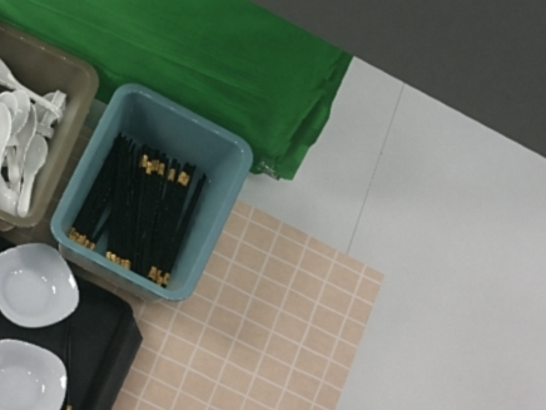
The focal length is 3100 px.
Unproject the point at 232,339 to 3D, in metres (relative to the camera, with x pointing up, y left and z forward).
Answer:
(-0.195, 0.059, 4.508)

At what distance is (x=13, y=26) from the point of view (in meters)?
4.518

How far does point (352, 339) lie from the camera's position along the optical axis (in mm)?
4573

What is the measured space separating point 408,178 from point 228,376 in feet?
1.546

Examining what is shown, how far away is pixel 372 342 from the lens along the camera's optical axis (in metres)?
4.583

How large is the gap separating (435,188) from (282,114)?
353mm

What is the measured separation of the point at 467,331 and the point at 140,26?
688 mm

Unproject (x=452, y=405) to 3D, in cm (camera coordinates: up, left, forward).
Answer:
(-29.5, -26.5, 457.9)

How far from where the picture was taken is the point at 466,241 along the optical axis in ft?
15.475

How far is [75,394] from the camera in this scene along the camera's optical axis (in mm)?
4381

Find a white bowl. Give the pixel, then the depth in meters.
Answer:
(53, 294), 4.435 meters

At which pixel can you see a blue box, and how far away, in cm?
(219, 144), 456.3 cm

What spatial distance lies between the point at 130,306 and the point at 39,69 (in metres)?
0.382

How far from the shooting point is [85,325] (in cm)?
443.6

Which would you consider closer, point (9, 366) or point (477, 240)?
point (9, 366)

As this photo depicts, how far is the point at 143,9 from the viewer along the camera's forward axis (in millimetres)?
4393

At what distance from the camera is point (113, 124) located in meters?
4.526

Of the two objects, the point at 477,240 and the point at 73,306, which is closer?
the point at 73,306

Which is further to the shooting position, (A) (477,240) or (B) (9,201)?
(A) (477,240)
